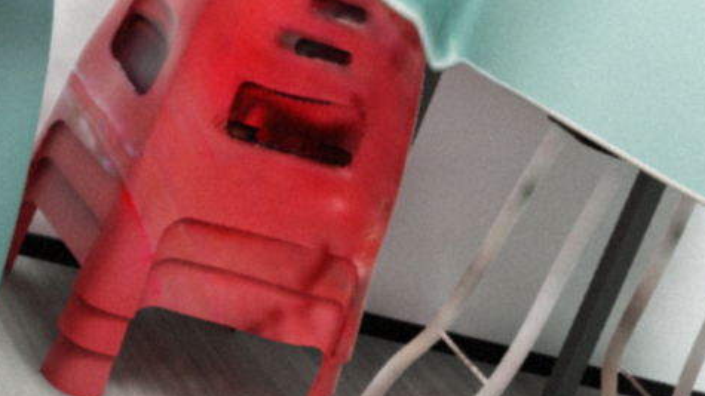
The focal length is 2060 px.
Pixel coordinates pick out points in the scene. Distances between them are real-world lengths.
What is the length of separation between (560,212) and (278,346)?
489 mm

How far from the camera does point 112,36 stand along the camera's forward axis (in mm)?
2365

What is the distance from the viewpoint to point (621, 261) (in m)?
2.808

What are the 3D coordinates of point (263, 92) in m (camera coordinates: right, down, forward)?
(-0.096, -0.113, 2.219)

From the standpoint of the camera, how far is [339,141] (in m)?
2.266

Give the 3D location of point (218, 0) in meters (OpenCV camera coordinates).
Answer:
(-0.141, -0.208, 2.174)

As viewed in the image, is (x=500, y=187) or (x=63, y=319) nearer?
(x=63, y=319)

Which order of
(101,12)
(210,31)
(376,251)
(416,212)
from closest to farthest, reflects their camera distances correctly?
(210,31) → (376,251) → (101,12) → (416,212)

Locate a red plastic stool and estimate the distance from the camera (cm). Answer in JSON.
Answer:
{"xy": [263, 298], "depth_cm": 227.5}

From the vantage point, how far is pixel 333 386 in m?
2.358

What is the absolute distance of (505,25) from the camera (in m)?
1.937

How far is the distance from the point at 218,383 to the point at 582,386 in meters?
0.755

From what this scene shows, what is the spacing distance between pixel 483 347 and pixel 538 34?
1.107 metres

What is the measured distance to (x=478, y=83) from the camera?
2.770 m

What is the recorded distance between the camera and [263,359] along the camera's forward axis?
8.466 ft

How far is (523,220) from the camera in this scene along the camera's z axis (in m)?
2.878

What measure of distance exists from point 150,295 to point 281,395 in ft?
1.042

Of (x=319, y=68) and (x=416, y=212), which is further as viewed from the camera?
(x=416, y=212)
